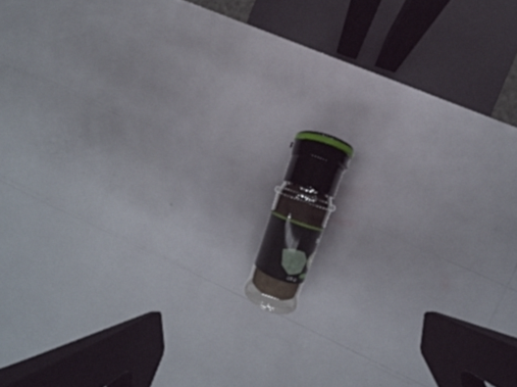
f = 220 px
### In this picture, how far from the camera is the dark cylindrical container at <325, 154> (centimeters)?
Approx. 13.0cm

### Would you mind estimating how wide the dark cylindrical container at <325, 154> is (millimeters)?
Approx. 35mm

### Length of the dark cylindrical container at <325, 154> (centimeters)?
Approx. 11.1cm

